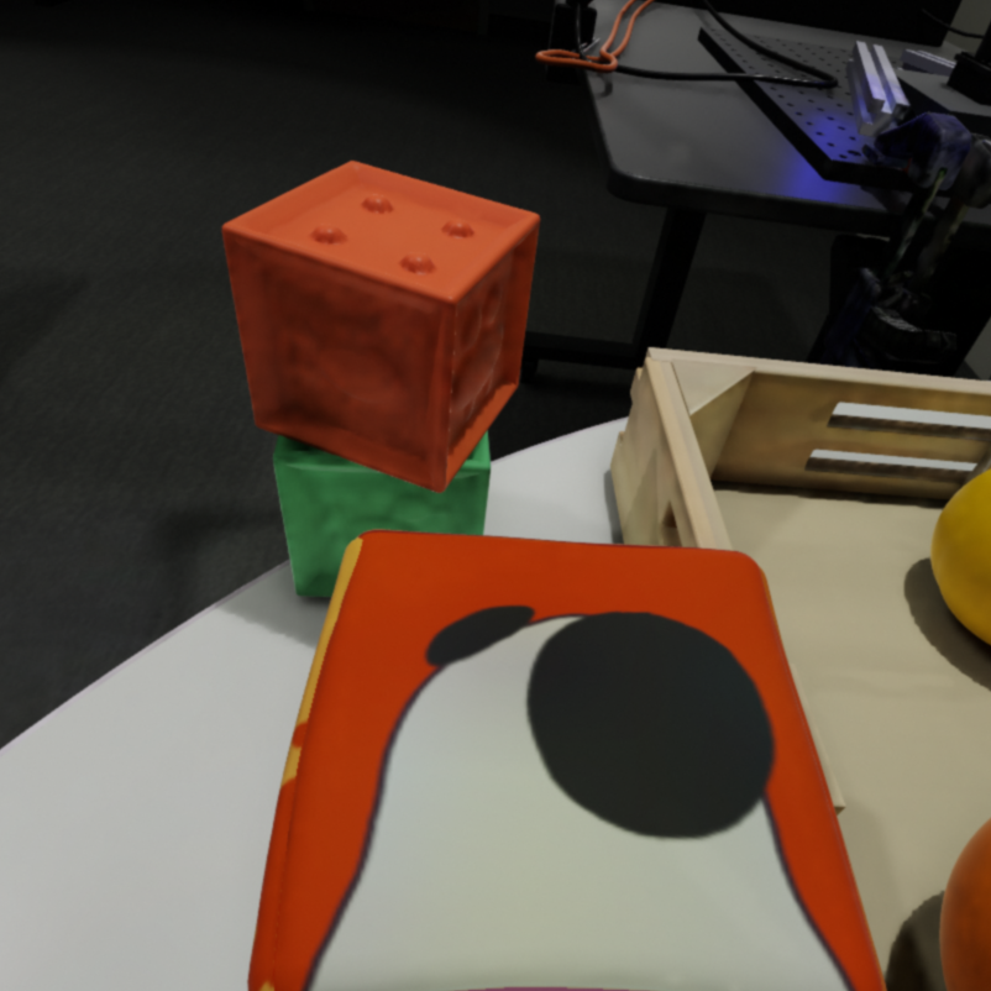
- I'm curious how wide the orange cube located at (405,288) is. Use a full sentence.
- The orange cube located at (405,288) is roughly 0.079 m across.
- Identify whichever of the orange cube located at (405,288) and the patterned toy cube located at (502,742) lies farther from the camera. Use a full sentence.
- Of the orange cube located at (405,288) and the patterned toy cube located at (502,742), the camera is farther from the orange cube.
